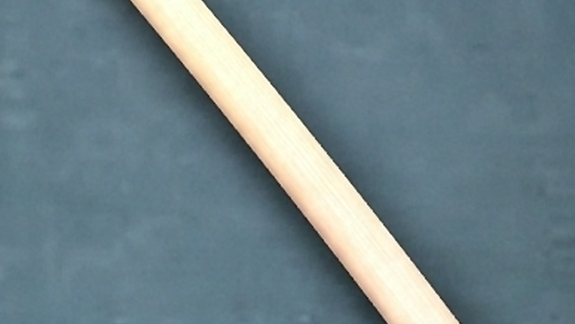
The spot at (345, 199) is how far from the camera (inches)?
40.4

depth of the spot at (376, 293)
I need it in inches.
40.0

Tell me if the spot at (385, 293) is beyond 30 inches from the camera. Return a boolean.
true

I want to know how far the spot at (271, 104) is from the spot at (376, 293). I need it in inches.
2.4

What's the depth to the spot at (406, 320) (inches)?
39.7

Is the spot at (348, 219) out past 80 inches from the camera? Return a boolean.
false

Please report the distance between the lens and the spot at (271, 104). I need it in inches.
41.0

